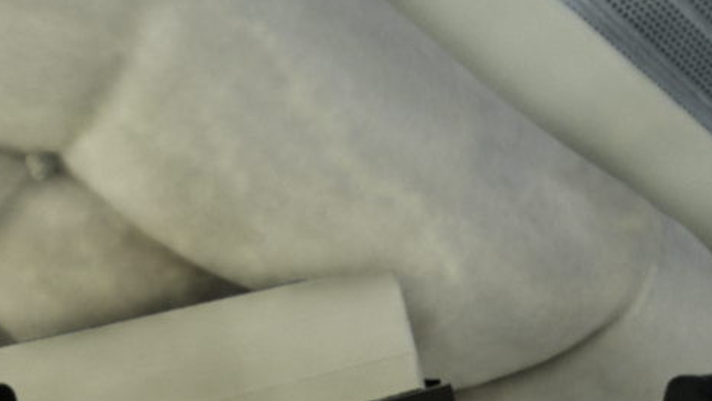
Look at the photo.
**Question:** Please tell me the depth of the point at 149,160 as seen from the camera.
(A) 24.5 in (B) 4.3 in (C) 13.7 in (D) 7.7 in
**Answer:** B

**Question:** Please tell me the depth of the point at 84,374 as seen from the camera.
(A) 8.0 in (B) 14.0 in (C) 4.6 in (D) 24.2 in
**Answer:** C

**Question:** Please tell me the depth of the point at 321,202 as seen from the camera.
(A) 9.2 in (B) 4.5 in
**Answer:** B

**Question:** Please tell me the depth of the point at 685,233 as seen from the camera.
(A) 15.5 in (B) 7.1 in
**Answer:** B

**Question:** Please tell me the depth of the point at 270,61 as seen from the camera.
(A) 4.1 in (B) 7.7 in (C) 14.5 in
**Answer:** A

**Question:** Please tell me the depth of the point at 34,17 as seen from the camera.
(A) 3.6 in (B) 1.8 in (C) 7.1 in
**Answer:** A

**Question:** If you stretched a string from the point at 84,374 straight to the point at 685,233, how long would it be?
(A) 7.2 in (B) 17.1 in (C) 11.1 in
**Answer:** A

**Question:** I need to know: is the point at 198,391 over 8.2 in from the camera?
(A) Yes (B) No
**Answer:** B

